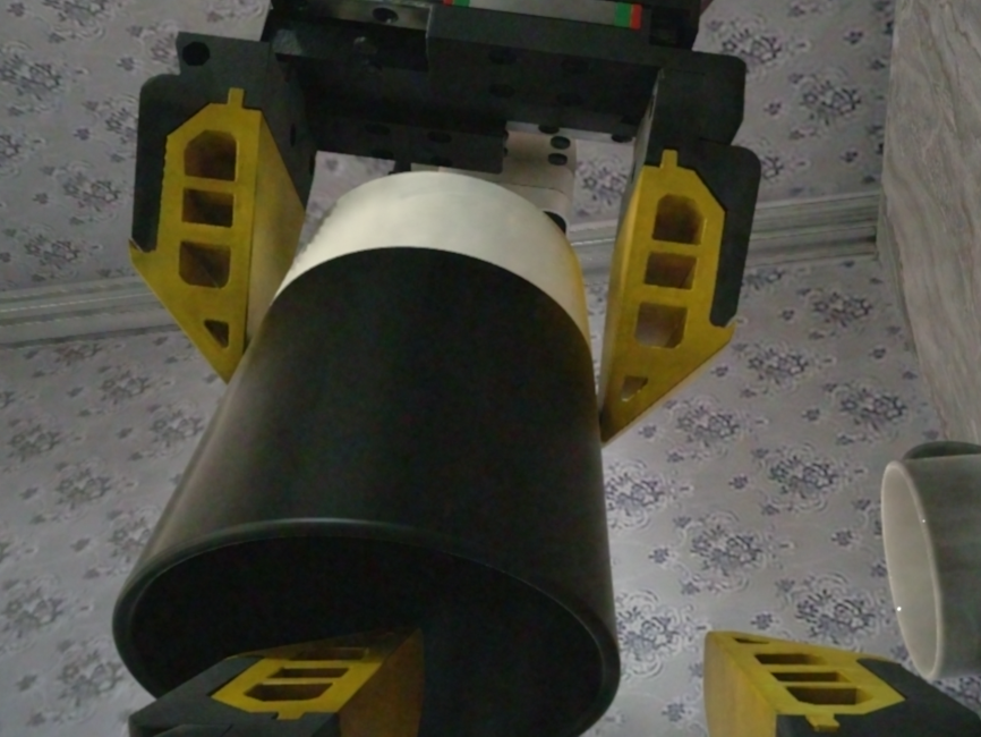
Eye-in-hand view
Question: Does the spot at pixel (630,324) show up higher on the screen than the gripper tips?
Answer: Yes.

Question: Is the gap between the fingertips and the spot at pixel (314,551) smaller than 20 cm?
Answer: Yes.

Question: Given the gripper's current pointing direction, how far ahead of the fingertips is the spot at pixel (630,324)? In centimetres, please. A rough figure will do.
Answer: About 5 cm.

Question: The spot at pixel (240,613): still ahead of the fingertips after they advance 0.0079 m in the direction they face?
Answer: Yes.

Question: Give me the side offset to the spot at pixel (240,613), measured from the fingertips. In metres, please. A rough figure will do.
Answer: I'd say 0.07 m to the left.

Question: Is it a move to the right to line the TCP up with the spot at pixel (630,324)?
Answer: Yes.

